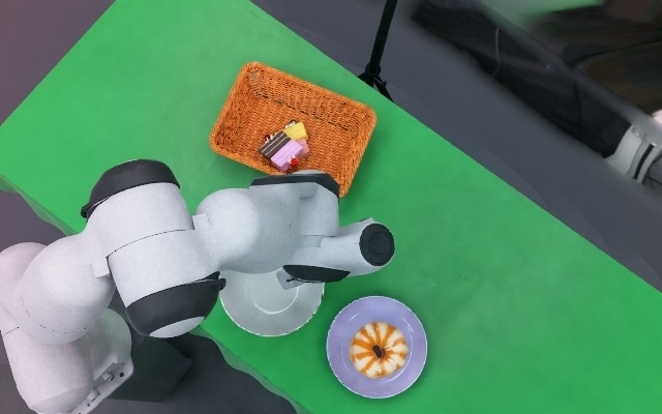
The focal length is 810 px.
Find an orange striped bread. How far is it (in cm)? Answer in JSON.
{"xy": [360, 344], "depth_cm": 154.9}
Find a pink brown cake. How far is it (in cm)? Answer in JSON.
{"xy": [279, 148], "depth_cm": 168.8}
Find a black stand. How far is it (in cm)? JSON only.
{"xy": [390, 5], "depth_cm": 179.3}
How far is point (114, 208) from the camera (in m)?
0.944
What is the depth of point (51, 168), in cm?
169.2
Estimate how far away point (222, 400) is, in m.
2.306
